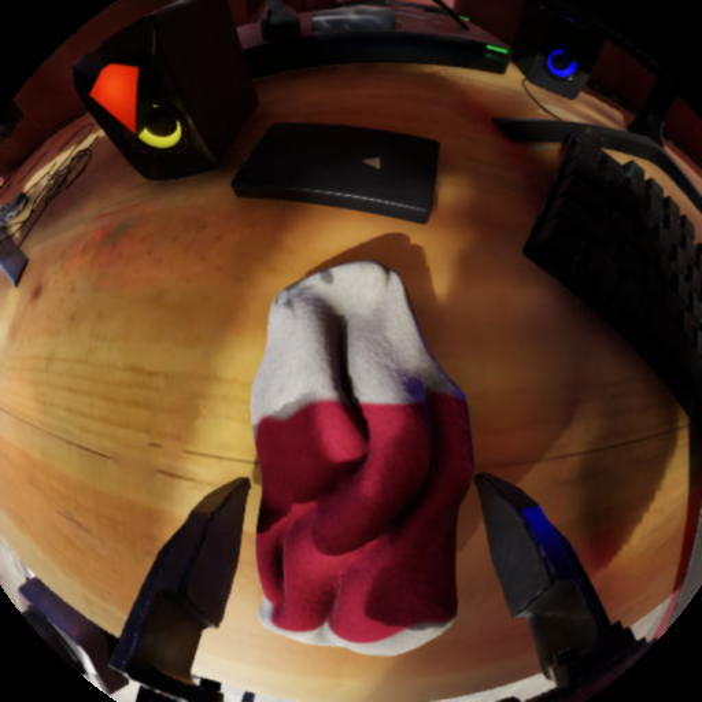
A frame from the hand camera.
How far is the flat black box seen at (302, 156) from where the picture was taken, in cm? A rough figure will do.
12 centimeters

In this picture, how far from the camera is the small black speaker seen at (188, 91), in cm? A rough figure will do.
8 centimeters

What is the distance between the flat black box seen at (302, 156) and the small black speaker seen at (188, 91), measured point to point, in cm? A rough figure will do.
7 centimeters

